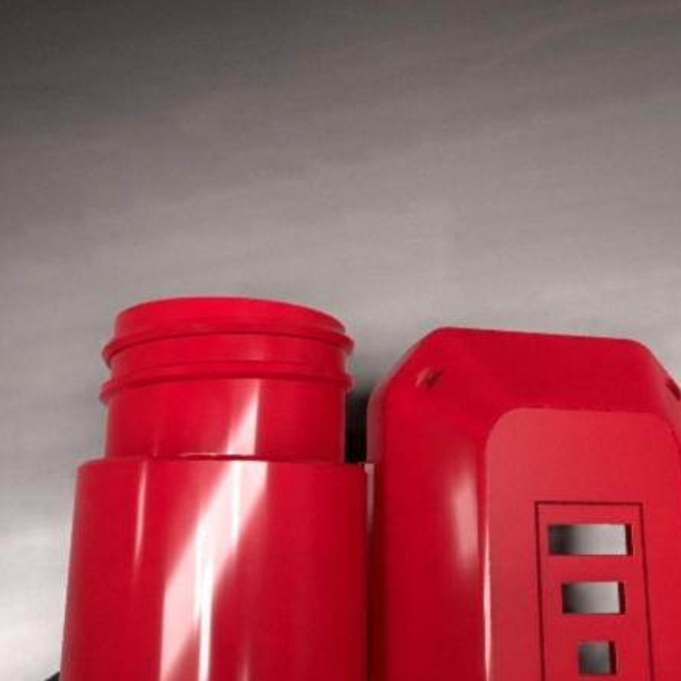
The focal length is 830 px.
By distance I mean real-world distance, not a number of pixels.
The spot at pixel (430, 319) lies at a distance from the spot at pixel (74, 461) of about 2.4 in.
The photo places the spot at pixel (647, 650) at a depth of 3.4 in.
The spot at pixel (140, 295) lies at roughly 5.4 in from the camera.
The straight-line distance between the spot at pixel (647, 650) and the spot at pixel (140, 295) is 3.6 in.
The spot at pixel (345, 473) has a depth from the camera of 3.5 in.
The estimated distance from the spot at pixel (345, 473) to the spot at pixel (635, 70) is 3.9 in.
The z-distance from the camera to the spot at pixel (430, 319) is 5.3 in.
